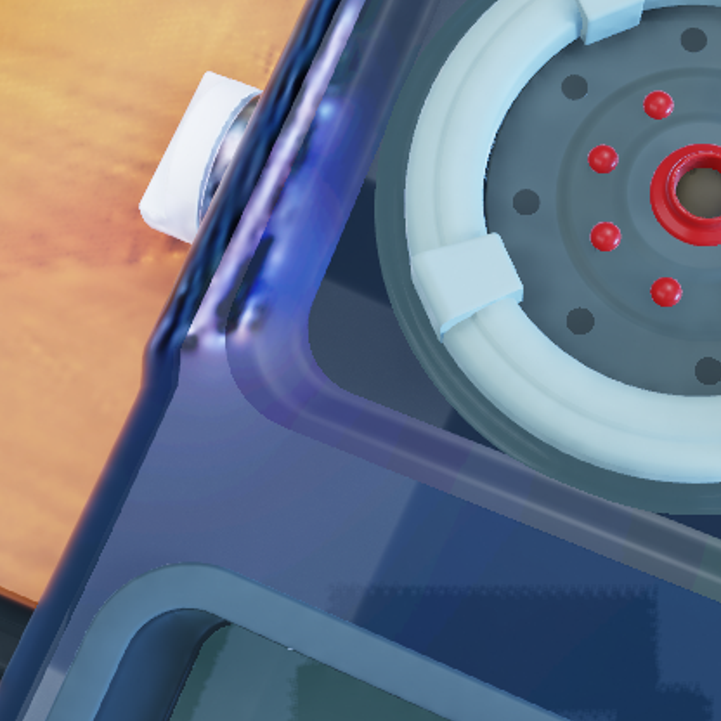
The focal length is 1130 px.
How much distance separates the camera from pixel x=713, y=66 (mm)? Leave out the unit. 166
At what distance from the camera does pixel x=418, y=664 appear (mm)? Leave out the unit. 150
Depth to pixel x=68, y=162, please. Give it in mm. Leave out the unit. 222
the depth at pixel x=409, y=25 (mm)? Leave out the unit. 175
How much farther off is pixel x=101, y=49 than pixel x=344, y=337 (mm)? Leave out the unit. 61
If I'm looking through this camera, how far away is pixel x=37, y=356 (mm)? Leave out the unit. 214
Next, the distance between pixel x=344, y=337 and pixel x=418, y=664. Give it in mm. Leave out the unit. 48
